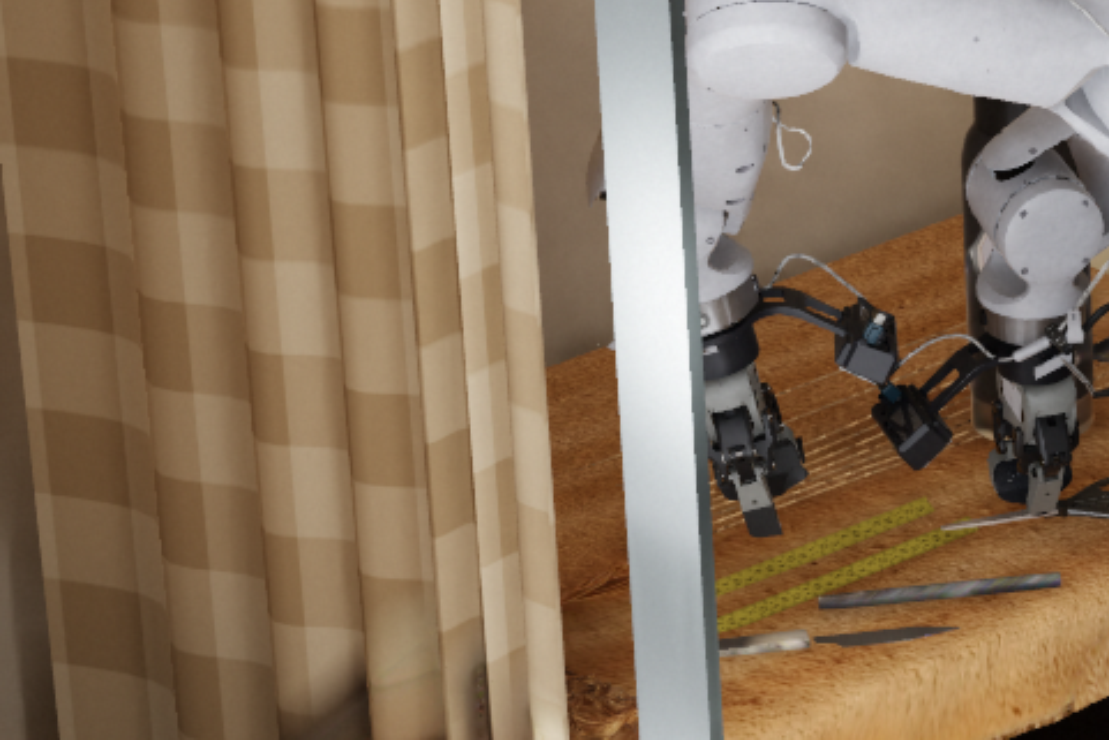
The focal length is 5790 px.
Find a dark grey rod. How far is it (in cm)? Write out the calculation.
Position in the image: (960, 589)
Opposite edges: (818, 603), (1060, 579)
Size in pixels = √((1060 - 818)² + (603 - 579)²) = 243 px
Physical size ≈ 17.6 cm
Distance = focal length · physical size / size in pixels = 5790 · 17.6 / 243 = 419.4 cm
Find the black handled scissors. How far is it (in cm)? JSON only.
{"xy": [1087, 503], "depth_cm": 423.9}
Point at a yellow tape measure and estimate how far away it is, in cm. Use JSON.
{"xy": [891, 554], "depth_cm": 423.2}
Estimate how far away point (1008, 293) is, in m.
4.126
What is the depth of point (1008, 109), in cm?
432.1
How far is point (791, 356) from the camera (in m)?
4.588
